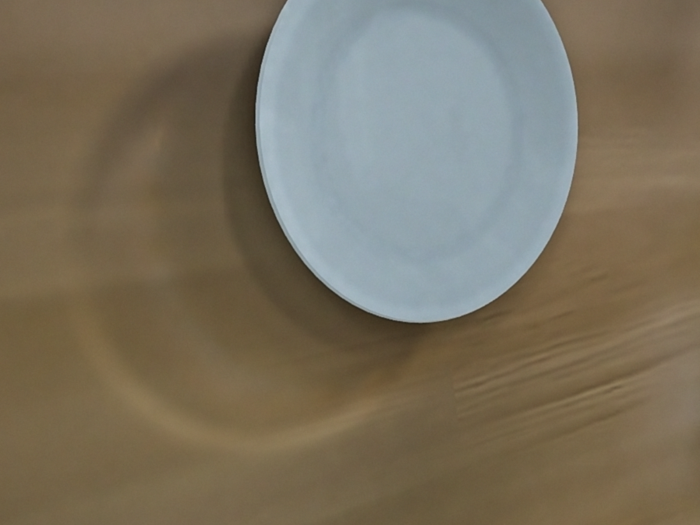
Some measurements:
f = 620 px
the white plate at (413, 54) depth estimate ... 25.4 cm
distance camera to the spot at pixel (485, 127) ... 27.5 cm
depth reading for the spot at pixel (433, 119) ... 26.2 cm
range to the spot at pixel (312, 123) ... 23.5 cm
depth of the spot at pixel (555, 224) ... 28.5 cm
